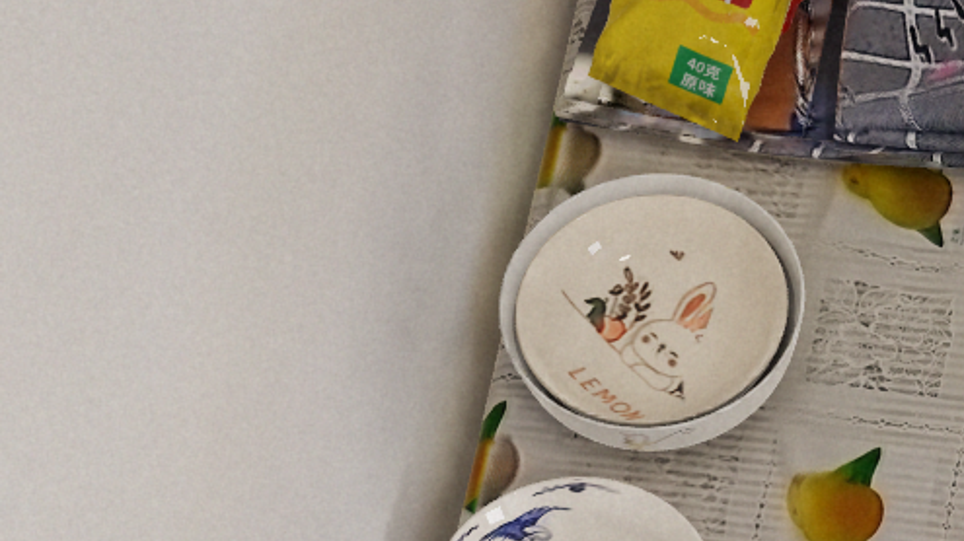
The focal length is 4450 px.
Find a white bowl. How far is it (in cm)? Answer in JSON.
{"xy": [696, 329], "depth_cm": 295.7}
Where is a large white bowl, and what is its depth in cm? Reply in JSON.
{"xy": [604, 432], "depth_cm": 286.4}
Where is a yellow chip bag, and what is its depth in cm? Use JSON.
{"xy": [694, 8], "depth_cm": 300.2}
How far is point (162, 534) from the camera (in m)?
2.341
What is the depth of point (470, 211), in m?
2.949
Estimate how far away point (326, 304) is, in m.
2.614
